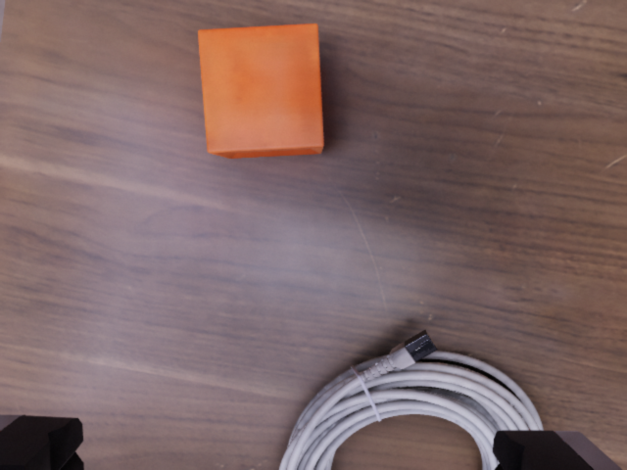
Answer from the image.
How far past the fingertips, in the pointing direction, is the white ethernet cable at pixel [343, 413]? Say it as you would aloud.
one hundred fifty-nine millimetres

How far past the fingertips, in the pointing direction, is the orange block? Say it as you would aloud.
one hundred twenty-five millimetres

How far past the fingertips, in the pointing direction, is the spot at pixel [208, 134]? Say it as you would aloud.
one hundred twenty-six millimetres

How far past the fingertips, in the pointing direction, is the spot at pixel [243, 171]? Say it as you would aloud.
one hundred seventy-eight millimetres

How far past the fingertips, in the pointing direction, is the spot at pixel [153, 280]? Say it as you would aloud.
one hundred eighty millimetres

